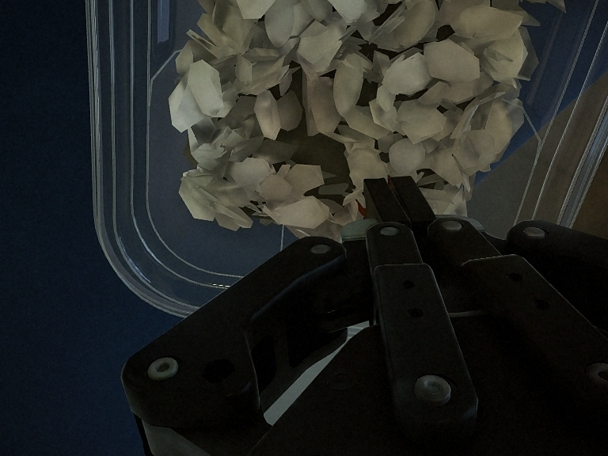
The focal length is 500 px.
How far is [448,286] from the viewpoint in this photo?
0.379 ft

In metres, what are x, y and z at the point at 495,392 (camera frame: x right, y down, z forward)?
(0.030, 0.026, 0.079)

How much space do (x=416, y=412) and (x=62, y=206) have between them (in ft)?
0.614

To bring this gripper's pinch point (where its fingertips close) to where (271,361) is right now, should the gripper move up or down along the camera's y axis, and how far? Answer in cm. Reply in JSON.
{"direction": "down", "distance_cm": 3.7}

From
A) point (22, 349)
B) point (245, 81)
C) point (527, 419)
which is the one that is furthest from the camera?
point (22, 349)

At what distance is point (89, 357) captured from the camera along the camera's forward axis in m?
0.246

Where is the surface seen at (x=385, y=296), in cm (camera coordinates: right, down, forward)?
(1.5, 1.3, 9.3)

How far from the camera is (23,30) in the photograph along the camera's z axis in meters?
0.182

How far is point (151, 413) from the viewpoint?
0.083 m

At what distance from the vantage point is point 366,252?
0.127m

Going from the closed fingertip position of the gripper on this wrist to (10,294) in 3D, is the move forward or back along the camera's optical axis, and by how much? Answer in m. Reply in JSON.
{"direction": "forward", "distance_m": 0.059}

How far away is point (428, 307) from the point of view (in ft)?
0.294

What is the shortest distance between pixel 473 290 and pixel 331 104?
8.4cm

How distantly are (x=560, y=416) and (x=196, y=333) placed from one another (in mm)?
62

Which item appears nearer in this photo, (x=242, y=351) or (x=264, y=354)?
(x=242, y=351)

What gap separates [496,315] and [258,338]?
46 mm

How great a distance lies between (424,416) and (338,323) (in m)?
0.055

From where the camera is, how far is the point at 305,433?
0.074m

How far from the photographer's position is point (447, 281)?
116 mm

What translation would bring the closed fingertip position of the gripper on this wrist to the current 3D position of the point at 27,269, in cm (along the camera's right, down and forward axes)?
(-15.2, 2.7, 5.4)

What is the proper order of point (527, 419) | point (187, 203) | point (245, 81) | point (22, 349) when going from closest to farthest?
point (527, 419), point (245, 81), point (187, 203), point (22, 349)

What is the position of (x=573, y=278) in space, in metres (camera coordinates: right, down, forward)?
(0.065, 0.012, 0.120)

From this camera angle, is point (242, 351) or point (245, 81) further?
point (245, 81)

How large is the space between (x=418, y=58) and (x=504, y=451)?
0.118m

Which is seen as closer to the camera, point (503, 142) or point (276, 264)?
point (276, 264)

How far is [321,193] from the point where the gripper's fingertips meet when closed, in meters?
0.024

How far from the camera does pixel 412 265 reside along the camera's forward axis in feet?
0.335
